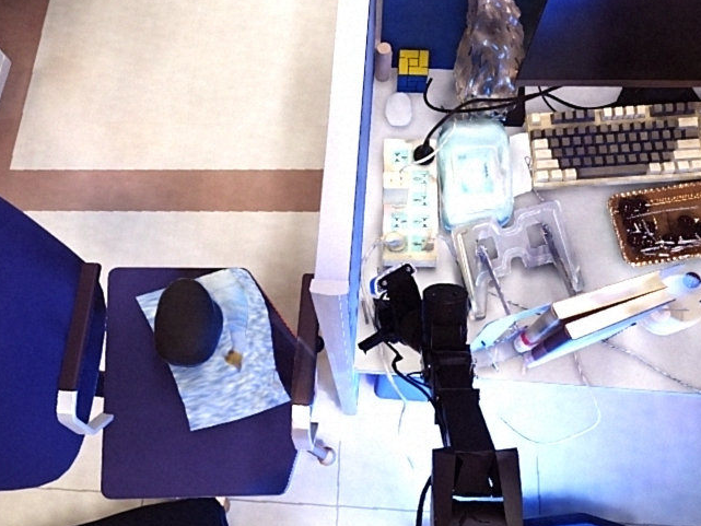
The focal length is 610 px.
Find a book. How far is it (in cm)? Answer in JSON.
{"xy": [561, 342], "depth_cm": 80.2}
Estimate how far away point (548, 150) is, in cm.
106.5
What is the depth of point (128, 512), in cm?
157.6
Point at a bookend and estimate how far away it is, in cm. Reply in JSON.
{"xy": [475, 268], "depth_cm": 101.8}
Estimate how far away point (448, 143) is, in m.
1.064
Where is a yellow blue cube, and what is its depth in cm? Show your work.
Location: (408, 66)
Edge pixels: (412, 50), (412, 92)
Size in the image = 92 - 50 = 42 px
Actual size ≈ 7.4 cm
Distance = focal length * actual size / size in the image = 610 * 7.4 / 42 = 107.5 cm
